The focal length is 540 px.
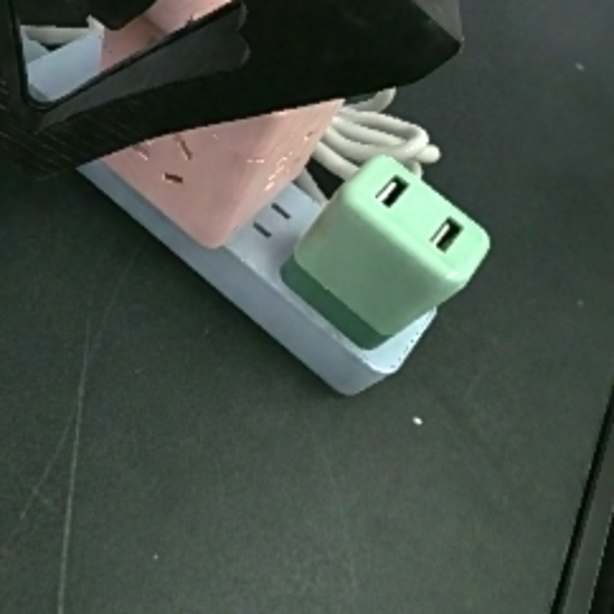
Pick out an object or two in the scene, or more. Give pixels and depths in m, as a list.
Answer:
- green plug (412, 232): 0.151 m

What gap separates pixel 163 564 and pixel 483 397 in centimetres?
14.1

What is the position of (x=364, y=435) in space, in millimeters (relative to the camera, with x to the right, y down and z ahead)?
(16, 46, 202)

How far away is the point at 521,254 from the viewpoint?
28.7cm

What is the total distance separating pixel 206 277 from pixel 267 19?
15.3cm

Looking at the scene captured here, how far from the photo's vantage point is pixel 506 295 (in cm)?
26.9

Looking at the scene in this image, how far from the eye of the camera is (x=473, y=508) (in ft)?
0.677

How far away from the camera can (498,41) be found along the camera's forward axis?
0.386 m

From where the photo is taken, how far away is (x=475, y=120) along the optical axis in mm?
331

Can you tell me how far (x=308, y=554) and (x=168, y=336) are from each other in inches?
3.34

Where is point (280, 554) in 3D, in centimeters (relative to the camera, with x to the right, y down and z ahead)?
(-1.1, 7.7, 16.8)

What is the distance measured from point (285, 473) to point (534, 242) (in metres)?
0.181

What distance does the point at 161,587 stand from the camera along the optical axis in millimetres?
148

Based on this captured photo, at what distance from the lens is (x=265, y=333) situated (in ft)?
0.673

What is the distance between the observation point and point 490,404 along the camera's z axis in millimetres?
233
